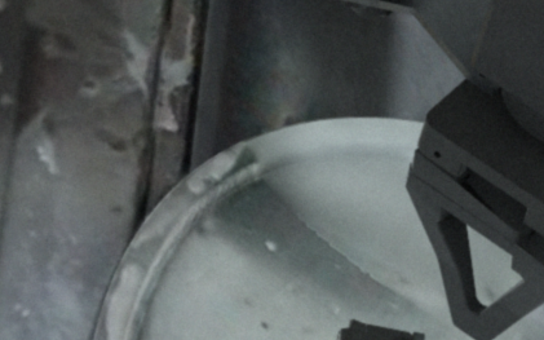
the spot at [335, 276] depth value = 1.35 m
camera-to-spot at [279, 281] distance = 1.34 m
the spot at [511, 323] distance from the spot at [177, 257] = 0.15 m
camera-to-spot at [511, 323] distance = 1.24 m
